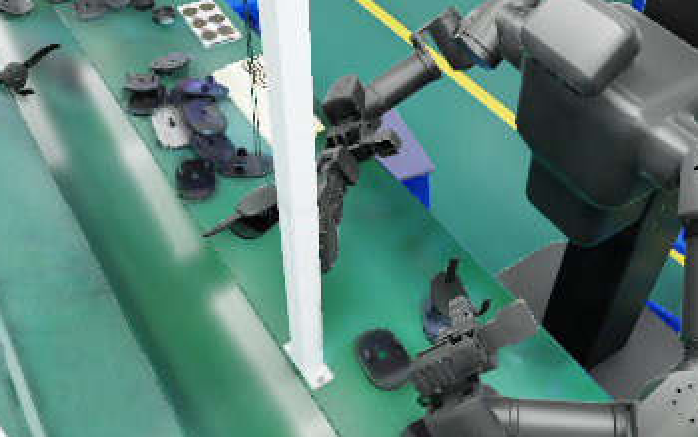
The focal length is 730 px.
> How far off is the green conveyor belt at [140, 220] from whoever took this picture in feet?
5.1
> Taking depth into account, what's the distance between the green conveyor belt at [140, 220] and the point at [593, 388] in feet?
3.1
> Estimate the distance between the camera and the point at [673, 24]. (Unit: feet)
3.7
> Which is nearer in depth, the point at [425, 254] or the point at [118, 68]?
point at [425, 254]
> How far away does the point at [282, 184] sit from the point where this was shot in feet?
3.2
